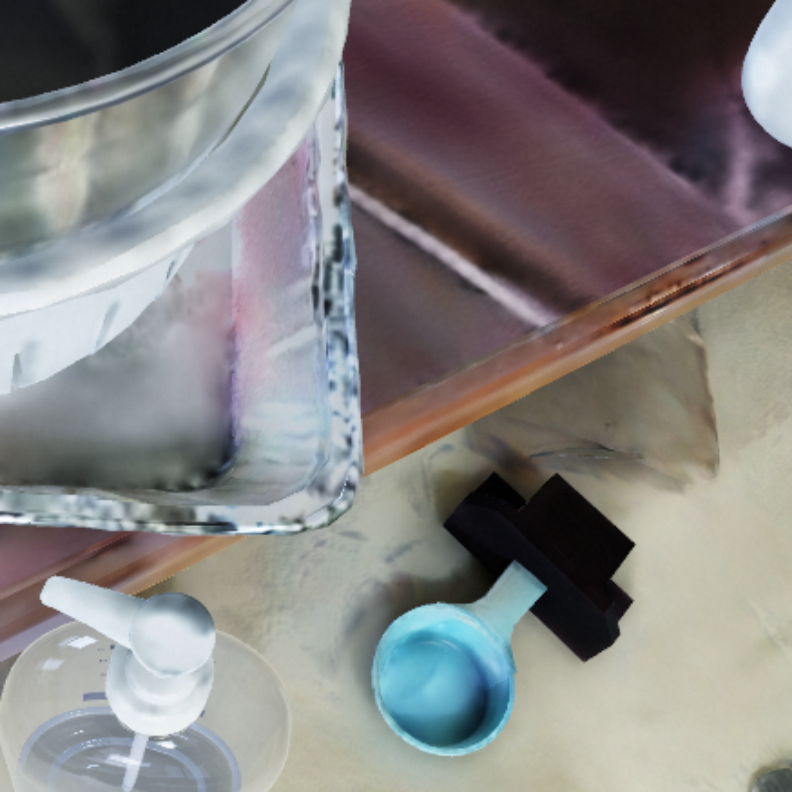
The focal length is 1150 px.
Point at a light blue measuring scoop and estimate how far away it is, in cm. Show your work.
Position in the image: (417, 687)
Opposite edges: (393, 730), (596, 507)
Size in the image = sqrt((596 - 393)^2 + (730 - 507)^2) = 302 px
True size ≈ 15.4 cm
Depth = focal length * true size / size in the image = 1150 * 15.4 / 302 = 58.6 cm
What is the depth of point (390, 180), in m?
0.51
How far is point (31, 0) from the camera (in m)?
0.40
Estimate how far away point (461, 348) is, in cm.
48.1
